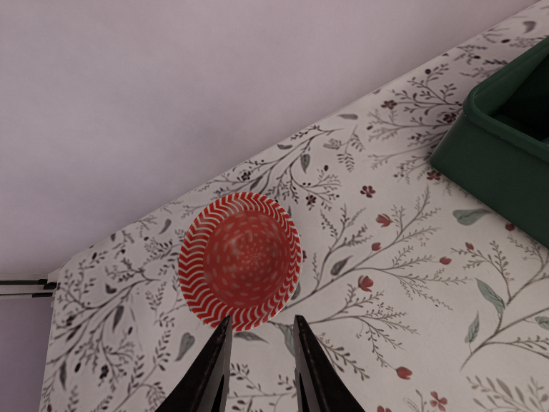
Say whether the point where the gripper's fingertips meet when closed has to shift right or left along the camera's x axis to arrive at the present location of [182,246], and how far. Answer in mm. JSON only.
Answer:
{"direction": "left", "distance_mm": 86}

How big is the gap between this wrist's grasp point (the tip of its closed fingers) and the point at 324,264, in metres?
0.134

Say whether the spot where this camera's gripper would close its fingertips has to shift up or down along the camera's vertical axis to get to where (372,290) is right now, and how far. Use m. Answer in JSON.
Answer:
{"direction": "down", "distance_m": 0.029}

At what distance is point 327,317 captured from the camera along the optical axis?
186 mm

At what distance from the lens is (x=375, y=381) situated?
159 mm

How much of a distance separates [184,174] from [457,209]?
35.0 cm

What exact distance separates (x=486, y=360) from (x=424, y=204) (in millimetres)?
141

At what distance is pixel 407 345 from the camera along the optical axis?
0.534 feet

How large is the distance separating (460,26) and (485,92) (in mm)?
200

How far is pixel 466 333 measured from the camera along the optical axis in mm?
156

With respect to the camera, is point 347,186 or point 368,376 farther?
point 347,186

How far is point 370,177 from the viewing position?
0.750 ft

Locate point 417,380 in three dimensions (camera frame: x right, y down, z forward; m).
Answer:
(0.124, 0.152, 0.153)

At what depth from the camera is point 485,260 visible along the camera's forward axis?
0.170m

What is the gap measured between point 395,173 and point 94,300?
0.470 metres

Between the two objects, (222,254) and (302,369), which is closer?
(302,369)

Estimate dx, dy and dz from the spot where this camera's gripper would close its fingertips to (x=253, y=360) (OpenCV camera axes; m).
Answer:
(-0.018, 0.107, 0.101)

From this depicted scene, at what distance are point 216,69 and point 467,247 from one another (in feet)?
1.021

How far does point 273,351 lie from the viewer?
0.614 ft

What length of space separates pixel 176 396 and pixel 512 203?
27.3cm

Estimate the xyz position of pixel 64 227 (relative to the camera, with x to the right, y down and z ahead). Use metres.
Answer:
(-0.310, 0.031, 0.260)

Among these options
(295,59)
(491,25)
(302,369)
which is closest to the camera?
(302,369)

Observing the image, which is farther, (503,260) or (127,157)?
(127,157)

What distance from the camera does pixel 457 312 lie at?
0.162 meters

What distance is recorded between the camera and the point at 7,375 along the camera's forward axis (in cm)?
26.1

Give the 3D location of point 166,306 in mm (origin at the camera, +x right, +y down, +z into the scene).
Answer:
(-144, 135, 236)

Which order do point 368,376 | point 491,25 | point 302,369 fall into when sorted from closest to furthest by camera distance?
point 302,369 < point 368,376 < point 491,25
